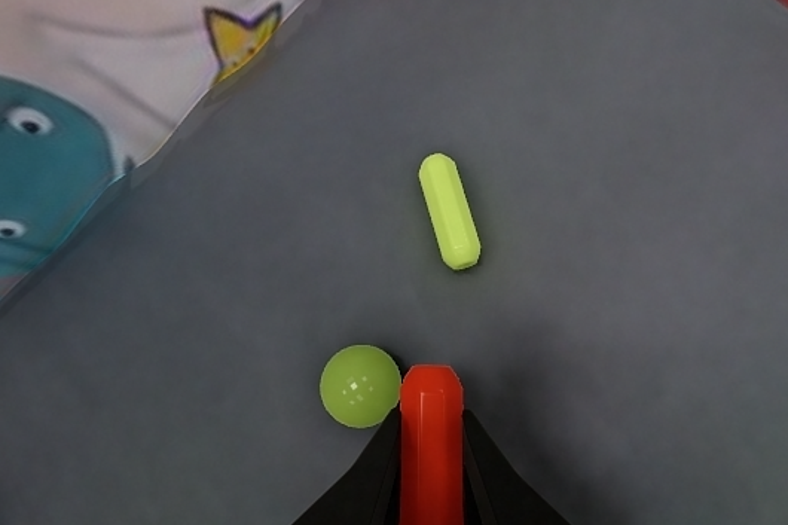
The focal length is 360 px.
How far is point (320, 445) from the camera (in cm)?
17.7
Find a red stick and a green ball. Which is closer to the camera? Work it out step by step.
Red stick: pixel (439, 399), depth ≈ 9.7 cm
Green ball: pixel (359, 377), depth ≈ 14.4 cm
Compare the depths: 9.7 < 14.4
Answer: red stick
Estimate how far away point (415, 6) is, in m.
0.200
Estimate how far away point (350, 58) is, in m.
0.203
